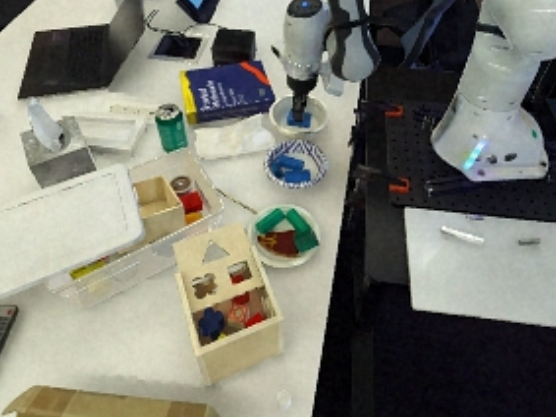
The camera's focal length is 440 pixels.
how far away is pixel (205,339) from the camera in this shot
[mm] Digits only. 842
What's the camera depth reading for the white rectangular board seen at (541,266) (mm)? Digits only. 755
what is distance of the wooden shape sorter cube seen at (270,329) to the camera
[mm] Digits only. 735
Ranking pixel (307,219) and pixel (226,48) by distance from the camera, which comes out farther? pixel (226,48)
